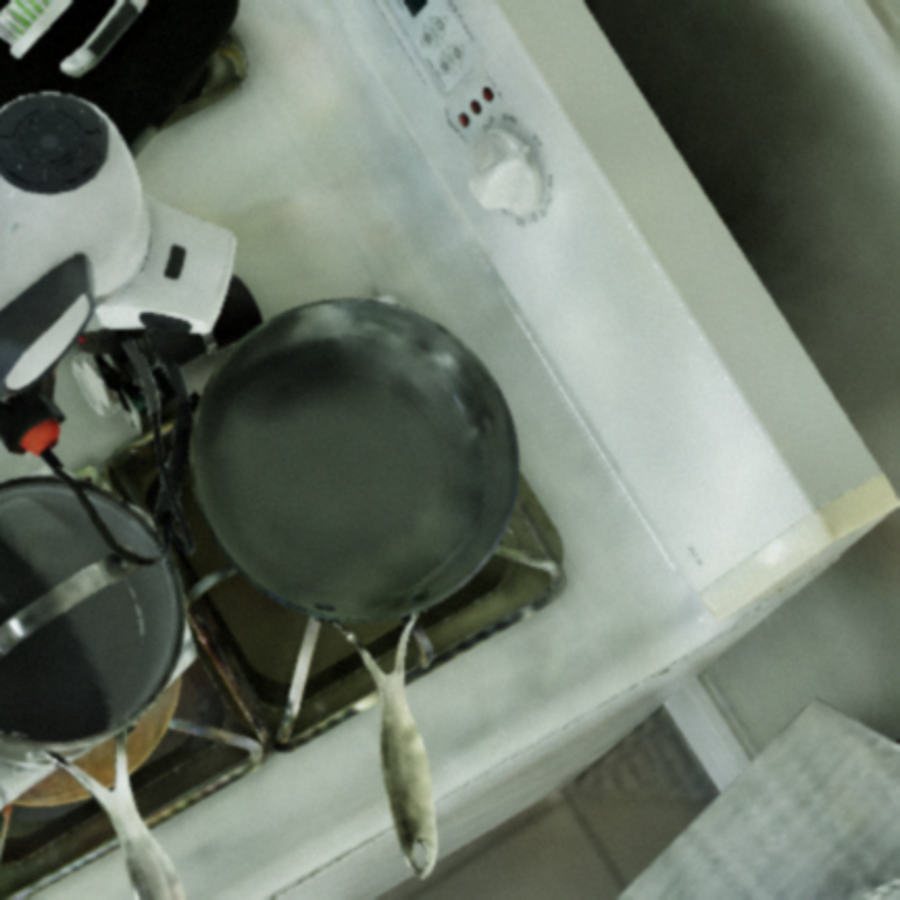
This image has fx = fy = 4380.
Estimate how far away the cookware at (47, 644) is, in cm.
267.0
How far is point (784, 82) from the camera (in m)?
2.837
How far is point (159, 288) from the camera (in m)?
2.577
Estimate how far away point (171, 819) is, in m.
2.744
